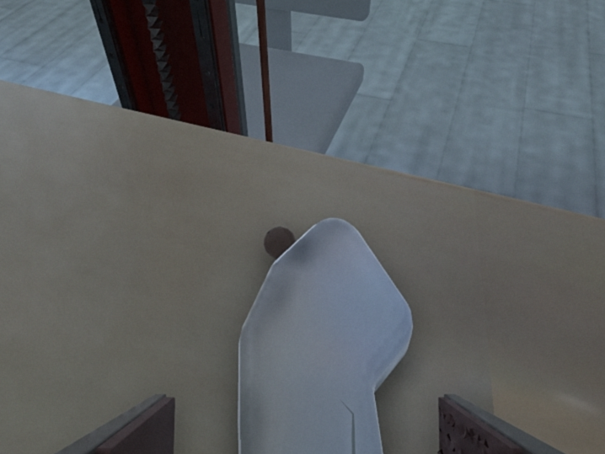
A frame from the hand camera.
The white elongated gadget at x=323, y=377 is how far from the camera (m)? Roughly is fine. Depth: 0.16 m.
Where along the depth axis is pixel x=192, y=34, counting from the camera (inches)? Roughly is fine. The depth is 23 in.
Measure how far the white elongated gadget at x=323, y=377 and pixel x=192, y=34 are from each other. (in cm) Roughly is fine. My estimate is 51 cm.
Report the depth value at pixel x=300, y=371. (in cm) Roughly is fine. 16 cm, roughly.
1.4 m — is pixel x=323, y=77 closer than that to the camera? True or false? true
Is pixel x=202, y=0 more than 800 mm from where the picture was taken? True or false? false
